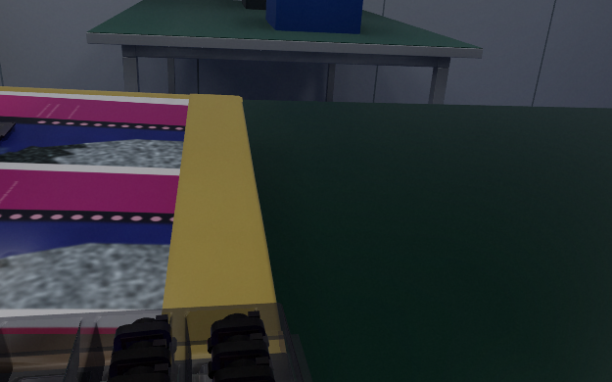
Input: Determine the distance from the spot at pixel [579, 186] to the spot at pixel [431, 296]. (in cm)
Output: 32.1 centimetres
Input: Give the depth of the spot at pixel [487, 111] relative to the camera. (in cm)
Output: 92.9 centimetres
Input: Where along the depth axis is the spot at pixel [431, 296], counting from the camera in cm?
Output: 38.1 centimetres
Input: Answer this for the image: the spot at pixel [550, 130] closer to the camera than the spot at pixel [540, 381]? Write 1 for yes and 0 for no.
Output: 0
